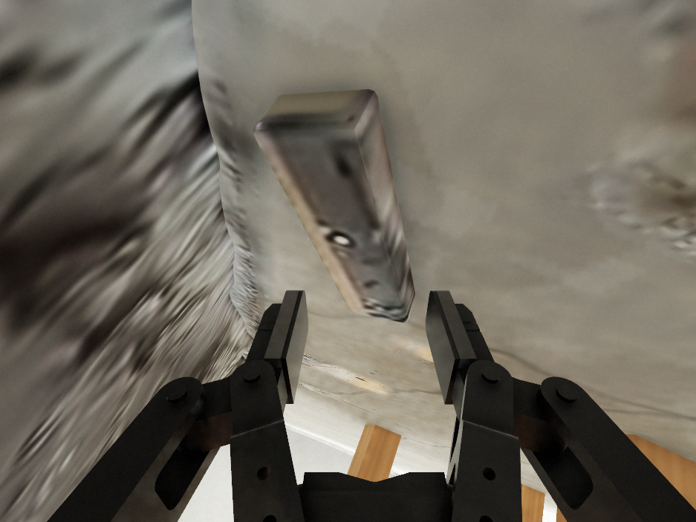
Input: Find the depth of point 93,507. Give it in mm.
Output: It's about 68 mm away.
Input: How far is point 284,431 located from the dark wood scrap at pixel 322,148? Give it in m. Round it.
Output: 0.07 m
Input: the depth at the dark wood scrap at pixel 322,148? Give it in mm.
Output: Its depth is about 83 mm.
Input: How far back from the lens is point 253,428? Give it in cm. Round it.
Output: Approximately 8 cm.
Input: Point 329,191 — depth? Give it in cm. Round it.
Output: 10 cm, roughly.
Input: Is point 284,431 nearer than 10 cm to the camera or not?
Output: yep
